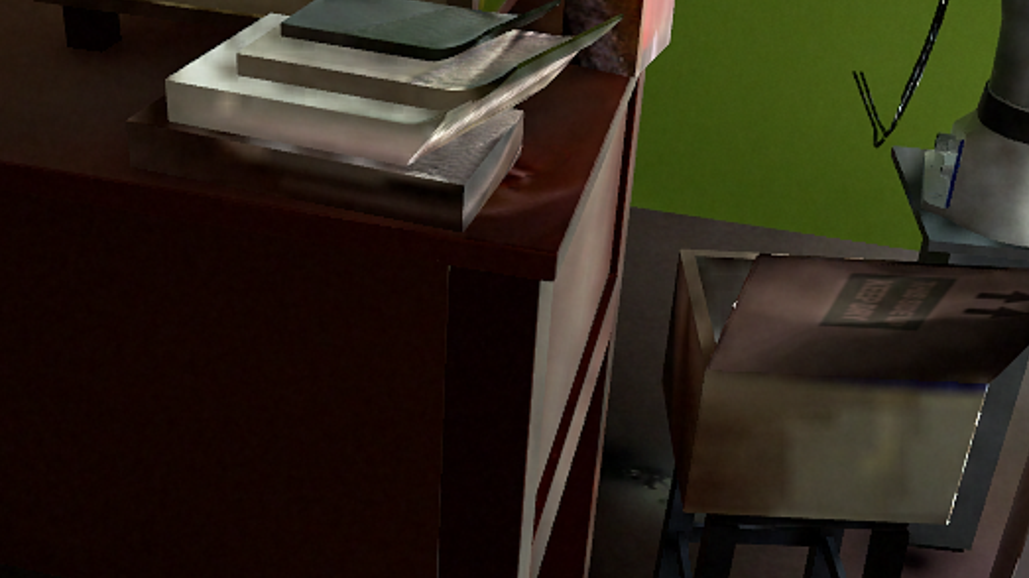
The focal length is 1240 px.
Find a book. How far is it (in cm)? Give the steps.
Location: (384, 73)
Endpoints: (238, 72), (556, 61)
Apparent span = √((556 - 238)² + (72 - 61)²) = 318 px
Physical span ≈ 16.4 cm
Depth = focal length × physical span / apparent span = 1240 × 16.4 / 318 = 63.9 cm
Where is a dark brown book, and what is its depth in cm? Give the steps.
Location: (488, 156)
Endpoints: (129, 156), (507, 171)
Apparent span = √((507 - 129)² + (171 - 156)²) = 378 px
Physical span ≈ 19.7 cm
Depth = focal length × physical span / apparent span = 1240 × 19.7 / 378 = 64.6 cm
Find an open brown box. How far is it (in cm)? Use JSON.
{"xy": [815, 402], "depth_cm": 105.2}
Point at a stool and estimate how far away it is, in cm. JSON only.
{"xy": [892, 553], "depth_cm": 114.6}
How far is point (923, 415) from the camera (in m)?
1.06
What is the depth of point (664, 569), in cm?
137.3
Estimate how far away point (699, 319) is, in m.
1.10
